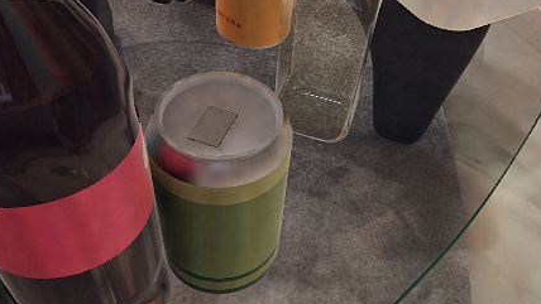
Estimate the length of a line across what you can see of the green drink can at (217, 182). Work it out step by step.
Actual size ~ 6.3 cm
Opposite edges: (154, 194), (288, 169)
Size in the image = sqrt((288 - 154)**2 + (194 - 169)**2) = 136 px
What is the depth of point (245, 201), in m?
0.222
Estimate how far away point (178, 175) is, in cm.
21.0
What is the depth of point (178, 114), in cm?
22.4
